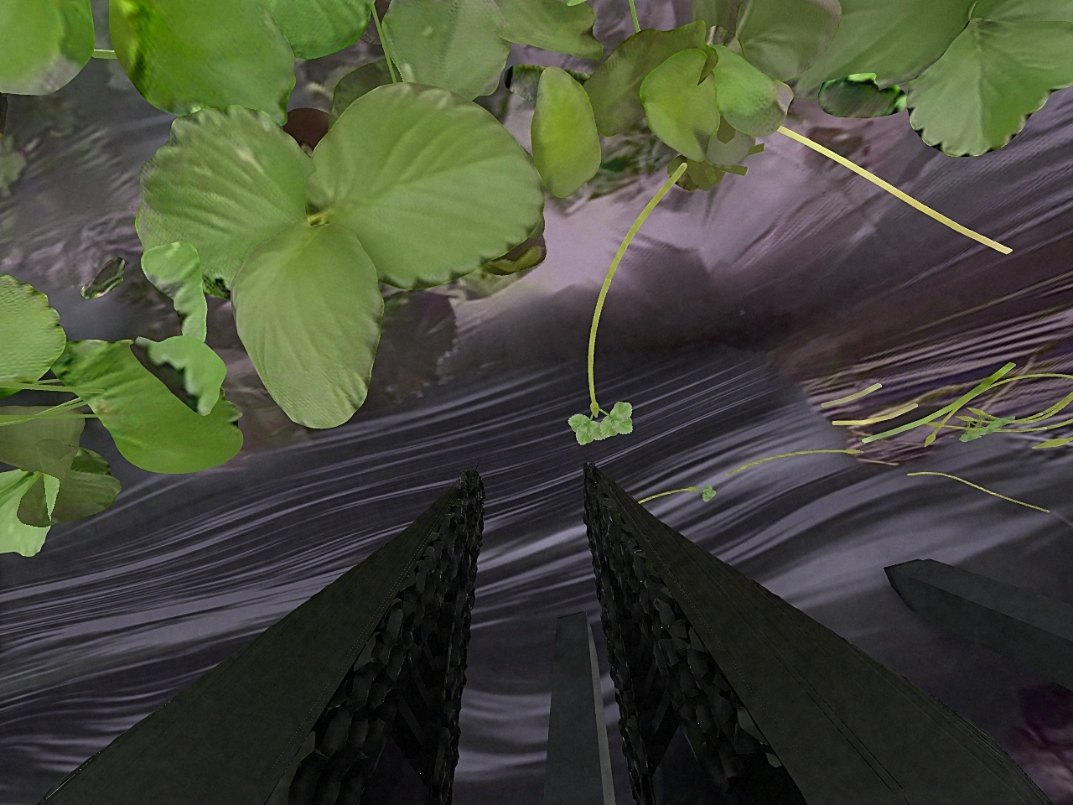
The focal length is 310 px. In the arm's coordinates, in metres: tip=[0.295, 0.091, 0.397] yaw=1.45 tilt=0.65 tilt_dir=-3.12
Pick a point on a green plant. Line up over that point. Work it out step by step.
Green plant: pixel (578, 424)
Going straight down, the gripper lands at: (560, 452)
Offset right in the picture ≈ 0.021 m
Offset up in the picture ≈ 0.026 m
Picture right, in the arm's axes = (cos(yaw), sin(yaw)) = (cos(1.45), sin(1.45)) = (0.121, 0.993)
Picture up, in the arm's axes = (-sin(yaw), cos(yaw)) = (-0.993, 0.121)
Move = offset right × picture right + offset up × picture up = 0.021 × (0.121, 0.993) + 0.026 × (-0.993, 0.121) = (-0.023, 0.024) m
New position = tip + move = (0.295, 0.091) + (-0.023, 0.024) = (0.272, 0.115) m
Distance to move = √((-0.023)² + 0.024²) = 0.033 m
Lined up before the move (within 0.02 m)? 0.033 ≥ 0.02, so no
